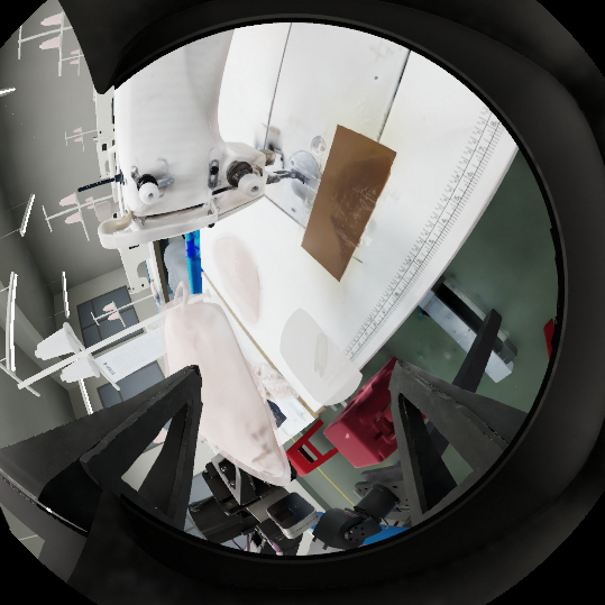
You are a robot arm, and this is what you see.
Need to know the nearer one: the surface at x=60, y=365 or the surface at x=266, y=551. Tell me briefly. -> The surface at x=266, y=551 is nearer the lens.
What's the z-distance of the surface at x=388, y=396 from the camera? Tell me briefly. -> 116.7 centimetres, roughly.
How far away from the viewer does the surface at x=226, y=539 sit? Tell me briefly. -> Looks like 24.6 centimetres.
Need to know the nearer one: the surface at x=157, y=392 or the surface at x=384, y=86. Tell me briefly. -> The surface at x=157, y=392, I think.
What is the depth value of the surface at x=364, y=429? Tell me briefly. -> It's 105.4 centimetres away.
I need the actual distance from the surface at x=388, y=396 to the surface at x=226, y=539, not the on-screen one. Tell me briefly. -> Around 106.9 centimetres, point to point.
